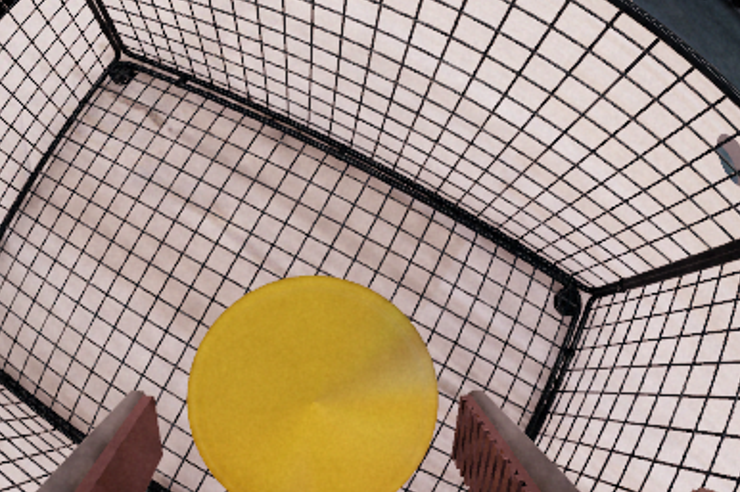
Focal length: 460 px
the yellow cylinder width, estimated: 0.058m
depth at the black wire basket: 0.224m
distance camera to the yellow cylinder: 0.103m
